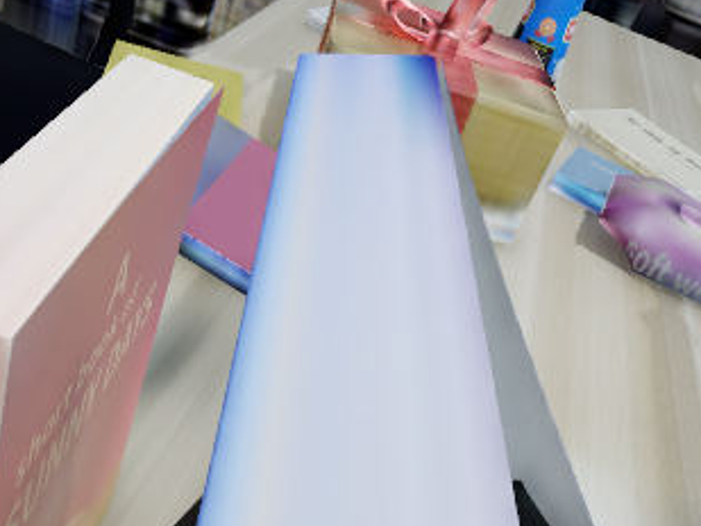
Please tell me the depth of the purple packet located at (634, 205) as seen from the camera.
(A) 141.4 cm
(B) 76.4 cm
(B)
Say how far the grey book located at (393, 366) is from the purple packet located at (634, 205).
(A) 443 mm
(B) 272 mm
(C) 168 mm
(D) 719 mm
(D)
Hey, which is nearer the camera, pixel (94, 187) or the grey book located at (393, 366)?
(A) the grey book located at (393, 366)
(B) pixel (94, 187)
(A)
